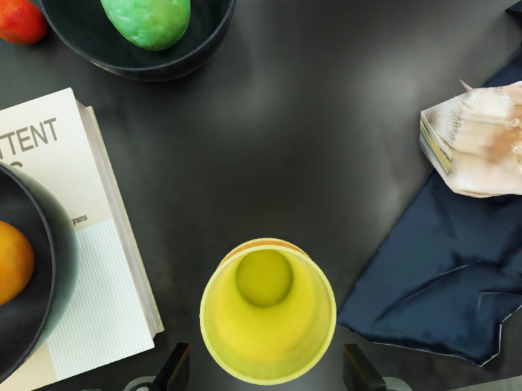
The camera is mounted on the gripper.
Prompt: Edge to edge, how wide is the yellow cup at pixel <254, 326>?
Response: About 7.8 cm

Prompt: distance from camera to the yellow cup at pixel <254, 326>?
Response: About 20.2 cm

